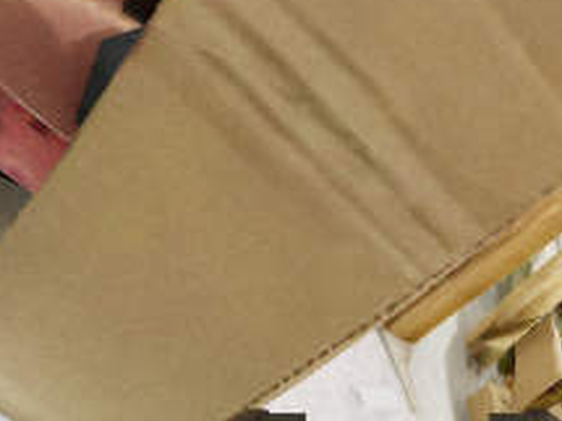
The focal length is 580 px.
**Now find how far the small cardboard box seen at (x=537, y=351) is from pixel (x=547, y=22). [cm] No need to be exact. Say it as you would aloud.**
Forty-eight centimetres

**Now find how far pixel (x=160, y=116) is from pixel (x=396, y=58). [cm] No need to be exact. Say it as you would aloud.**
Six centimetres

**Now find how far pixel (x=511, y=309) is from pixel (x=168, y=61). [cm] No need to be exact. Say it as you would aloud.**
Fifty-two centimetres

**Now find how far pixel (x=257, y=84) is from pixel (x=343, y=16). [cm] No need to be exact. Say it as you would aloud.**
Three centimetres

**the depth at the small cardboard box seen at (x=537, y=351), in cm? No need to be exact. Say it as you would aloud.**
Fifty-three centimetres

